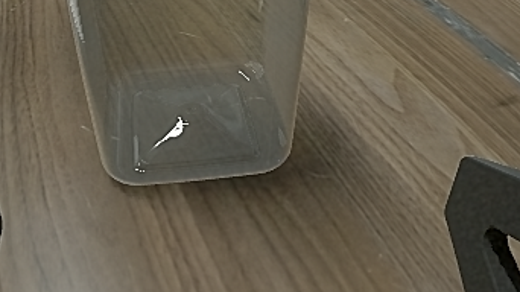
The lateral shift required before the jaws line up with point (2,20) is 0.15 m to the left.
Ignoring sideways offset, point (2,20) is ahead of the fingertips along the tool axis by 0.24 m.
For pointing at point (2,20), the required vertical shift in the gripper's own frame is down.
